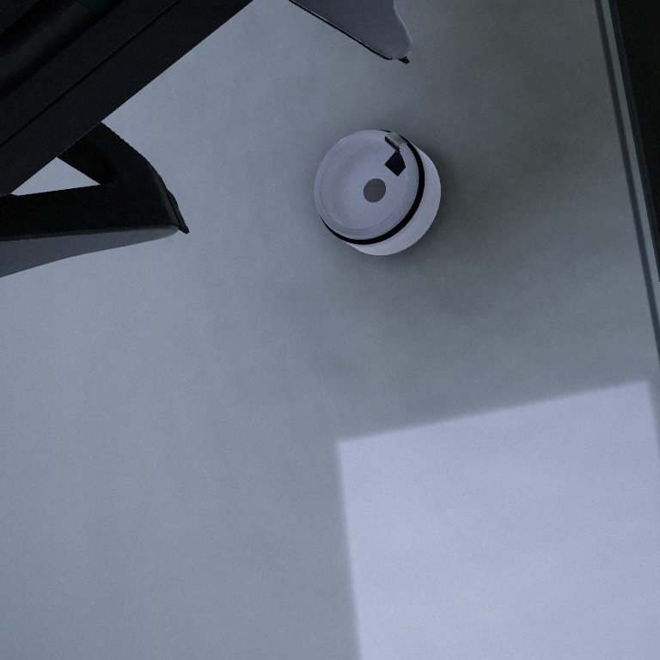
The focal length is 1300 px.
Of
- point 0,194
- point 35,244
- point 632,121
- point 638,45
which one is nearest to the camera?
point 0,194

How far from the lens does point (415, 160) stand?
0.938ft

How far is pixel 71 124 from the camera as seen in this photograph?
17.3 cm

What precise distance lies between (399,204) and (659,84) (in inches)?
9.63

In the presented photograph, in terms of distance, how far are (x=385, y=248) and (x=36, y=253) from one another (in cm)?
10.0

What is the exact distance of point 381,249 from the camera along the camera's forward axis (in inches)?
11.51

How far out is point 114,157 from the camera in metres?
0.244

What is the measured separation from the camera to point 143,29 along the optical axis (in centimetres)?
16.3

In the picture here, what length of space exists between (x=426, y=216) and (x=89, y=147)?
0.082m

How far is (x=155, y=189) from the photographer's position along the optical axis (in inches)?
9.91

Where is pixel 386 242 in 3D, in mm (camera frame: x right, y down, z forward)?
(13, -19, 289)

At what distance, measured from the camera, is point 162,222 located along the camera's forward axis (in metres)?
0.245

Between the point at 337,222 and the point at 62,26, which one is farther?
the point at 337,222

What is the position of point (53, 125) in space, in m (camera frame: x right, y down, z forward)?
(-0.037, -0.027, 0.172)

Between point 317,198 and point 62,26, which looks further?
point 317,198

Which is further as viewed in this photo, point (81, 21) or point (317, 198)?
point (317, 198)

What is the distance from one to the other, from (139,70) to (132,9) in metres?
0.012

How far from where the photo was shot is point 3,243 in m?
0.198

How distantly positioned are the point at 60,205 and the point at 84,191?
11mm

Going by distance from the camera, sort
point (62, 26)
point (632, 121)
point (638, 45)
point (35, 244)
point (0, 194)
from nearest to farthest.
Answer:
point (62, 26), point (0, 194), point (35, 244), point (632, 121), point (638, 45)

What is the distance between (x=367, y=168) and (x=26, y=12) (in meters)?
0.144

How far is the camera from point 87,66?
164 mm

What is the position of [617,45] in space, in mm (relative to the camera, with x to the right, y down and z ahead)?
(63, -62, 282)
